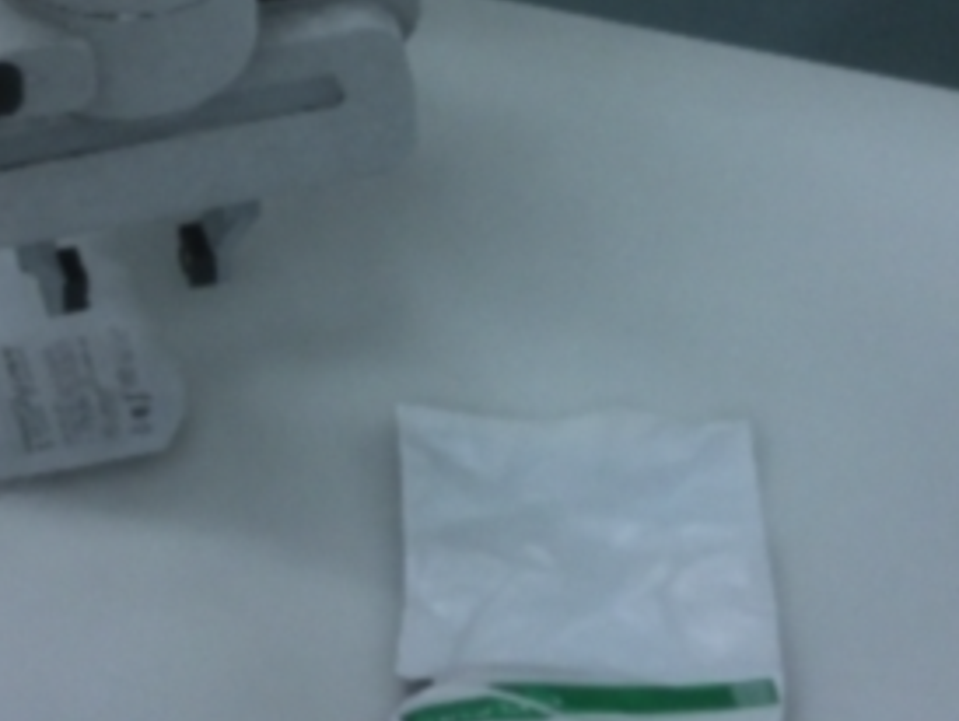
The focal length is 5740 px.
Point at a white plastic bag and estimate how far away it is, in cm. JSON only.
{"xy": [512, 586], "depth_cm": 193.3}
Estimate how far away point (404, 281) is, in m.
2.06
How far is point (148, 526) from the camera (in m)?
1.97
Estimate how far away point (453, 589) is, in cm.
193.5
